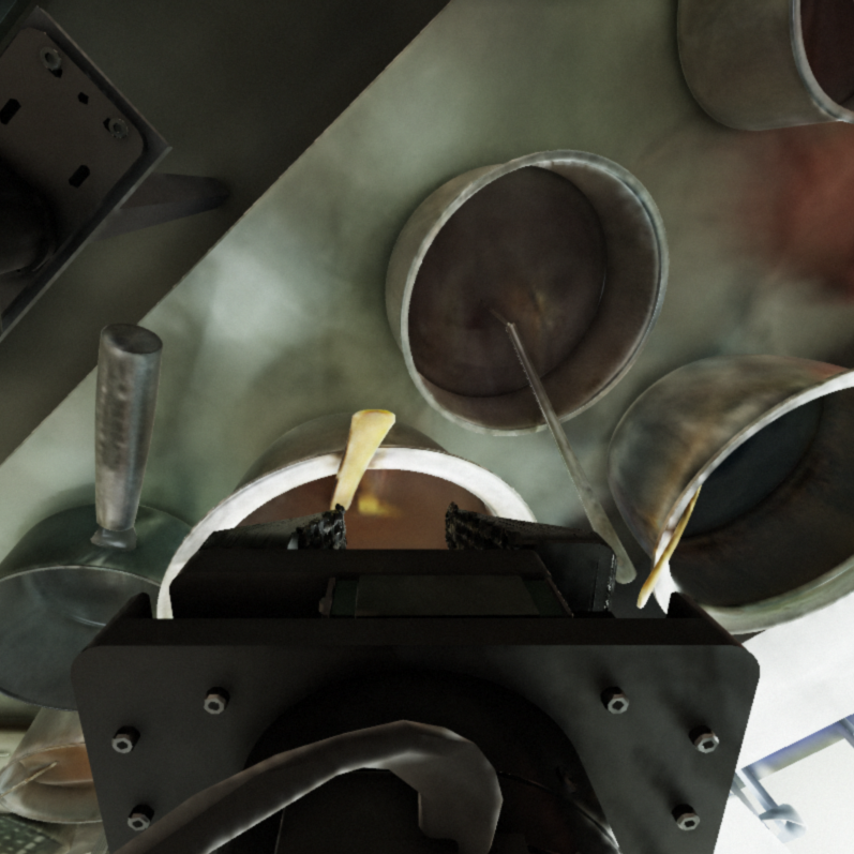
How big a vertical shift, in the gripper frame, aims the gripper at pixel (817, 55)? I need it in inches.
Nudge it 9.7 inches up.
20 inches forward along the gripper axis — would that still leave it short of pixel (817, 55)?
no
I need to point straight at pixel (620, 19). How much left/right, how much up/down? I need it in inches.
You'd go 5.9 inches right and 10.5 inches up.
